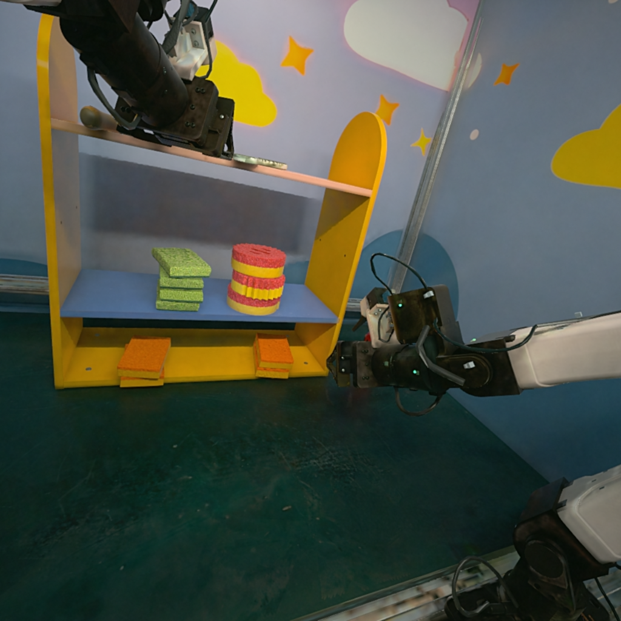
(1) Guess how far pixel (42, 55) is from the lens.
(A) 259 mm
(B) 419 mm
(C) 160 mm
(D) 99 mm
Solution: (B)
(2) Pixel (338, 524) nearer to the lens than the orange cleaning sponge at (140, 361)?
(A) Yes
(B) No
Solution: (A)
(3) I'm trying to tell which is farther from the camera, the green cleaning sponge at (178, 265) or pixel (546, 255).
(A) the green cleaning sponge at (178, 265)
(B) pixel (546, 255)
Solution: (B)
